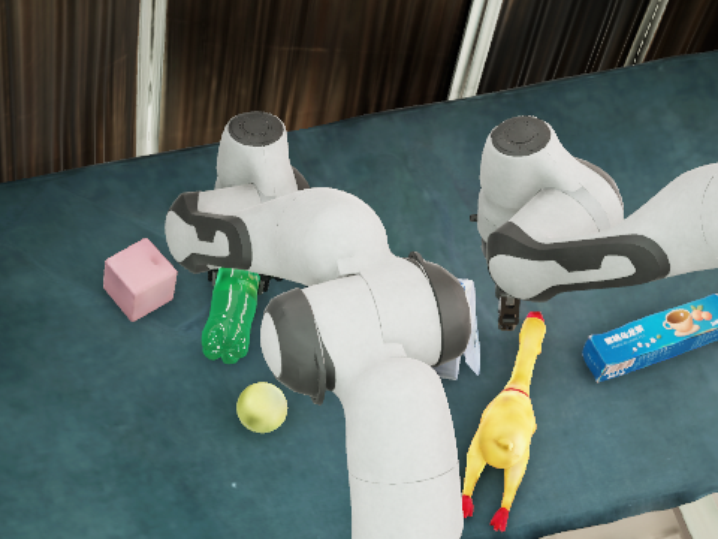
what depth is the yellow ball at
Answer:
around 2.25 m
